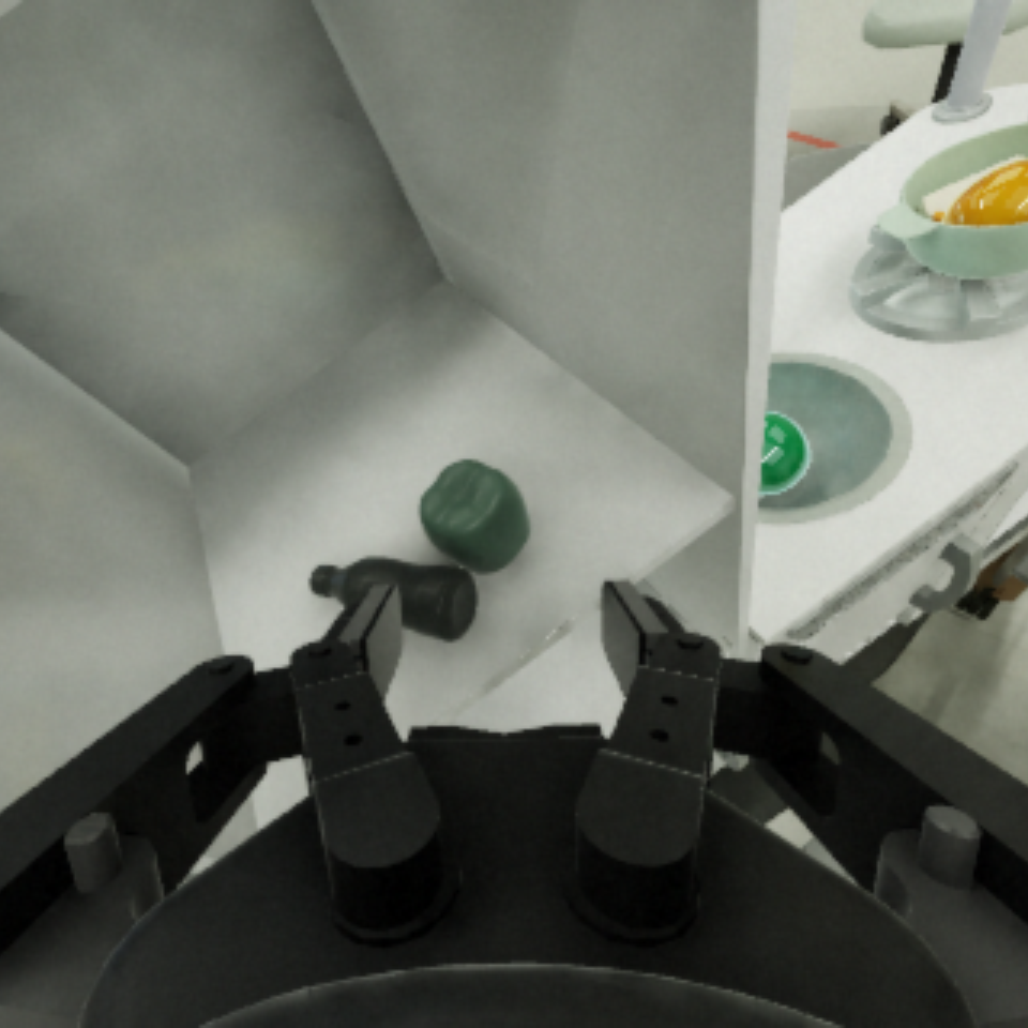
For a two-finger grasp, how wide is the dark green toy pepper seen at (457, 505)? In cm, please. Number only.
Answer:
4.9
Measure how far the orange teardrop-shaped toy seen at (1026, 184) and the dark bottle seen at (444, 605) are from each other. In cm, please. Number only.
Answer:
43.2
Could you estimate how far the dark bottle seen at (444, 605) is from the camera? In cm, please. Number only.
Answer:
20.2
